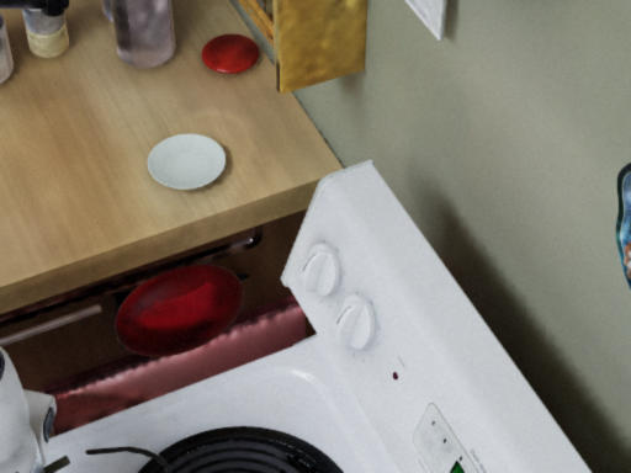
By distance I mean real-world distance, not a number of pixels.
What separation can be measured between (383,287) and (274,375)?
0.266 meters

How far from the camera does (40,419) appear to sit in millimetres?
1175

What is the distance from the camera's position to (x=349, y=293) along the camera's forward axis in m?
1.348

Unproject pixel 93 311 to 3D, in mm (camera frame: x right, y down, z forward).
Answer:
(-260, 87, 1669)

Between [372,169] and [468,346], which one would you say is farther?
[372,169]

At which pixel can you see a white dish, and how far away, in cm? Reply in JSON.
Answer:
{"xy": [186, 150], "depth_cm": 174.3}

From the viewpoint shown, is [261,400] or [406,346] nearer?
[406,346]

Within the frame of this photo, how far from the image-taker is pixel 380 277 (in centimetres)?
130.3

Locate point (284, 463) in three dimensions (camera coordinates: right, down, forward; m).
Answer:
(-0.032, 0.229, 1.436)

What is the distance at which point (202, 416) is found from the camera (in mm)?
1486

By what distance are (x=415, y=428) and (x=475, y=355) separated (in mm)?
92

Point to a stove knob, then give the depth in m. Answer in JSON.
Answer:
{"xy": [321, 282], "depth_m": 1.370}

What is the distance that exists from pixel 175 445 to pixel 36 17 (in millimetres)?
641

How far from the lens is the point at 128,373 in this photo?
1.907 meters

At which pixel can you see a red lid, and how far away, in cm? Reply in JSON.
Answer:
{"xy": [226, 51], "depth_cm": 185.7}

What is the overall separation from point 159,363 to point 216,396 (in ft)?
1.417

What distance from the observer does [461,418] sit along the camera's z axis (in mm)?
1213

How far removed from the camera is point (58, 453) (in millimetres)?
1454

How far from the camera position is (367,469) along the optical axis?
144.0 cm

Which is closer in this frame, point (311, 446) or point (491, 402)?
point (491, 402)
